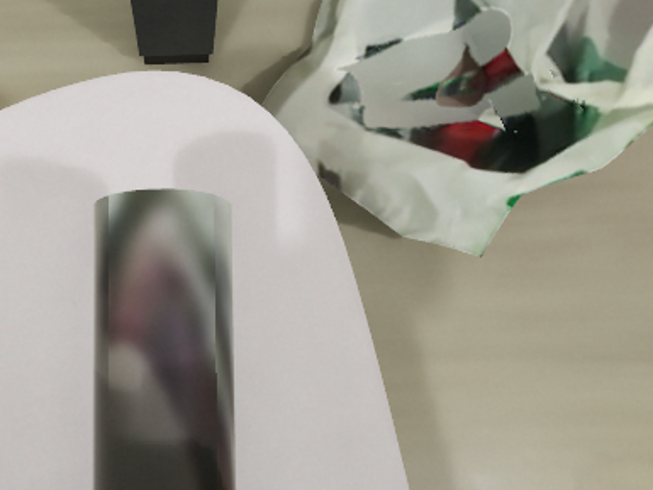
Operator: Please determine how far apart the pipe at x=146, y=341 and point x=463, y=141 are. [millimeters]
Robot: 391 millimetres or so.
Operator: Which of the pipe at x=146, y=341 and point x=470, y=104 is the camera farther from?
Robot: Point x=470, y=104 is the farther one.
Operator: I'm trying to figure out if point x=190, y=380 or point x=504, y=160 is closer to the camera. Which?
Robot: Should be point x=190, y=380.
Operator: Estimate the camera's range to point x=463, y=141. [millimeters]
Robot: Roughly 496 millimetres.
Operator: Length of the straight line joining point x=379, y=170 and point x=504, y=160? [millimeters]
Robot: Approximately 86 millimetres.
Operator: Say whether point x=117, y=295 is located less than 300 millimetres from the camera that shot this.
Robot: yes
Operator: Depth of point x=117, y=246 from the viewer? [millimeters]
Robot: Roughly 140 millimetres.
